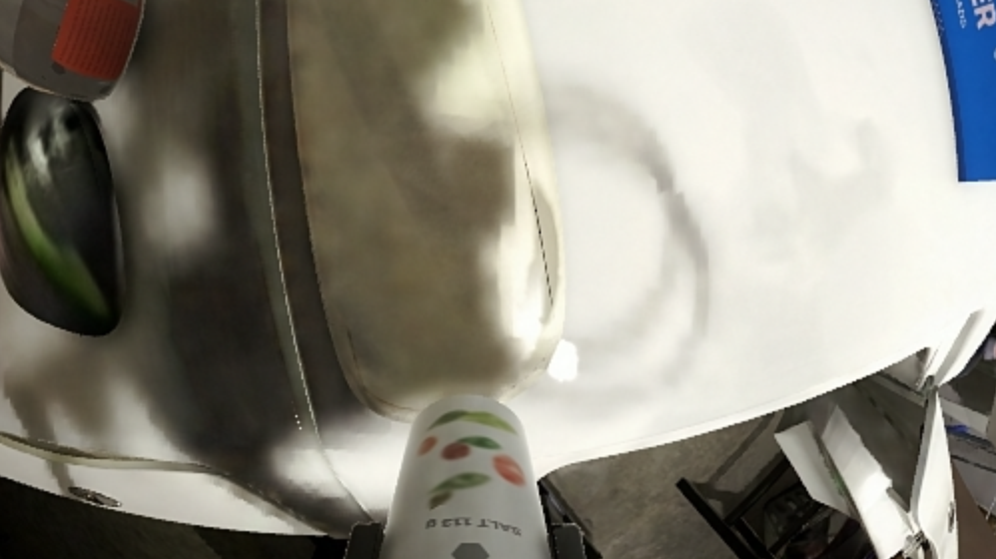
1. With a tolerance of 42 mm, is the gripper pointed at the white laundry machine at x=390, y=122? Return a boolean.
false
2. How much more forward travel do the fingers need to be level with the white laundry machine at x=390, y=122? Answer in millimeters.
161 mm
